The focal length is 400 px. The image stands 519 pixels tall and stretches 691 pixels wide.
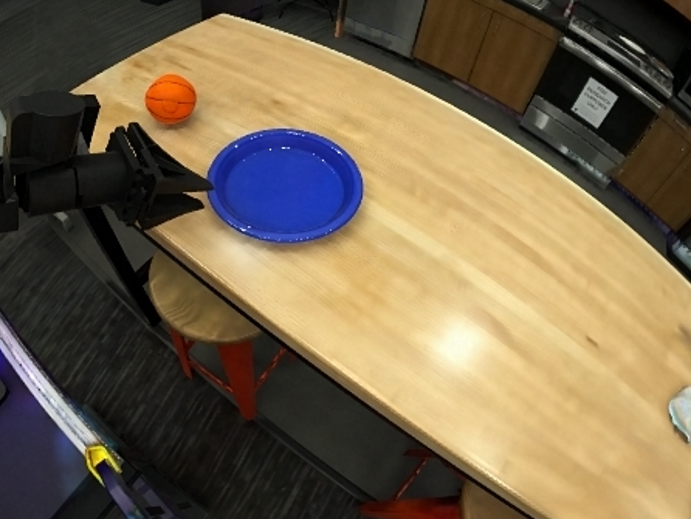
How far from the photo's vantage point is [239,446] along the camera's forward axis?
122.9cm

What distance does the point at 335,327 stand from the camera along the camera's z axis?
459 mm

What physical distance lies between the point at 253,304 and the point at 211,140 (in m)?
0.31

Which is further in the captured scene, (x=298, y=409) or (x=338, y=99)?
(x=298, y=409)

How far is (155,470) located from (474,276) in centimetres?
118.7

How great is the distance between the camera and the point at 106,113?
61.0 centimetres

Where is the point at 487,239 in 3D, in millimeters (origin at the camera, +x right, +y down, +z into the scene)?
(216, -32, 577)

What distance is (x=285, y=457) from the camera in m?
1.24

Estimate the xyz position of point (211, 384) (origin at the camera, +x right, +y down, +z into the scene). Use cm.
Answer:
(-48.0, 45.7, 132.9)

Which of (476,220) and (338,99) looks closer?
(476,220)

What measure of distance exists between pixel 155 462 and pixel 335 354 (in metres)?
1.11

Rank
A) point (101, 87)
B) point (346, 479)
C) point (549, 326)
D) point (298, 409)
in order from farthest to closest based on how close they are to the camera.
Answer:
point (298, 409)
point (346, 479)
point (101, 87)
point (549, 326)

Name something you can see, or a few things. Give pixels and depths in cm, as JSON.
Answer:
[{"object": "orange ball", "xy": [172, 90], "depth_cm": 55.0}, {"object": "blue plate", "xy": [315, 180], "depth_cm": 57.9}]

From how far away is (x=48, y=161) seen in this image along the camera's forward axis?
10.44 inches

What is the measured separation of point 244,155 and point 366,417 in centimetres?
110.9

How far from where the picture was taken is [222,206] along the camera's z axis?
0.50 m

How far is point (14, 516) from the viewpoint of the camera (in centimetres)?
25.7

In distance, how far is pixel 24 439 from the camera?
0.31m
